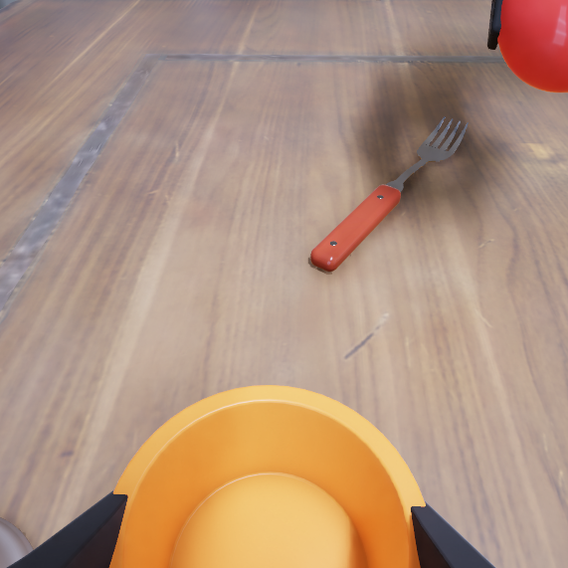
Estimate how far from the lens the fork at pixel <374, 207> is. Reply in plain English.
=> The distance between the lens and the fork at pixel <374, 207> is 11.7 inches.
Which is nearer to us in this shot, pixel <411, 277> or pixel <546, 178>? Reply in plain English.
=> The nearer to the camera, of pixel <411, 277> and pixel <546, 178>, is pixel <411, 277>.
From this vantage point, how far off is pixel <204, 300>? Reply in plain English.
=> From where the picture was taken, pixel <204, 300> is about 10.1 inches away.
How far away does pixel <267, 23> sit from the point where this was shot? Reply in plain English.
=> Pixel <267, 23> sits 23.3 inches from the camera.
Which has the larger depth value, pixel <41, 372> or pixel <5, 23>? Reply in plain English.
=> Between pixel <41, 372> and pixel <5, 23>, the object deeper in the scene is pixel <5, 23>.
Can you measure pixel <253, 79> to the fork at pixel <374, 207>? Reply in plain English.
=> Going straight from pixel <253, 79> to the fork at pixel <374, 207> covers 9.7 inches.
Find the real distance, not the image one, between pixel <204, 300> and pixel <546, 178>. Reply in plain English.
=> The segment joining pixel <204, 300> and pixel <546, 178> has a length of 10.1 inches.
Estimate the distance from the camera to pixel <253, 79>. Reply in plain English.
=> The image puts pixel <253, 79> at a depth of 18.5 inches.
